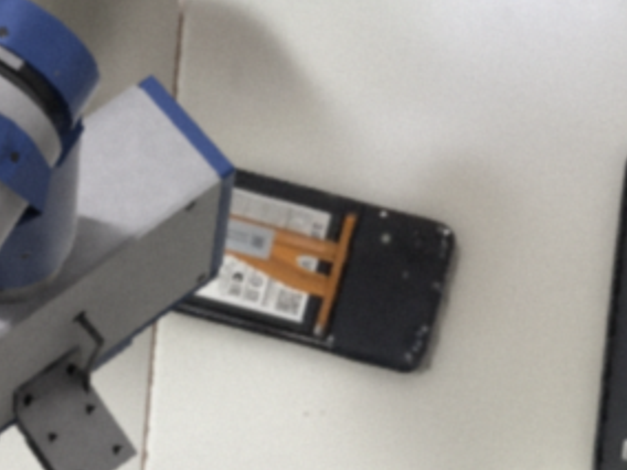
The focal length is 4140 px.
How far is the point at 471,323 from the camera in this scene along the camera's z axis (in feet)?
5.955

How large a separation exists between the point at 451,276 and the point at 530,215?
0.156ft

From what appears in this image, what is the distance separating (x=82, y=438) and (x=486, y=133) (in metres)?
0.522

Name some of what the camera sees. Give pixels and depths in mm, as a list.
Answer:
- open black phone [323, 241]: 1816 mm

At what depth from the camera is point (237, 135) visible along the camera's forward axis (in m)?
1.844

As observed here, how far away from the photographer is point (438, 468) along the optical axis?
1.785m

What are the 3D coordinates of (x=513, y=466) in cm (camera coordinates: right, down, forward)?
(8.6, 10.0, 178.8)

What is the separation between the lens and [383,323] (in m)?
1.802

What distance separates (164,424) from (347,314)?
0.309 feet

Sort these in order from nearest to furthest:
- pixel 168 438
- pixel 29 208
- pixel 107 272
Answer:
pixel 29 208, pixel 107 272, pixel 168 438

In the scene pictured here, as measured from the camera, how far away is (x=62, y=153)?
1.218m

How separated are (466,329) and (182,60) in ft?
0.589

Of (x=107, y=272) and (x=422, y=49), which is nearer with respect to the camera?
(x=107, y=272)

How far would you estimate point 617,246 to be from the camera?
6.000 feet

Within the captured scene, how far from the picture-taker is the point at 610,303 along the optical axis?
1817mm

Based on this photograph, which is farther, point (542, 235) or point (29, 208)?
point (542, 235)

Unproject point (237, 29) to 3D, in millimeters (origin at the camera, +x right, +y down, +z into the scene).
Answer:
(-34, -92, 1866)

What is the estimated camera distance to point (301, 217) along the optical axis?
1.821 meters
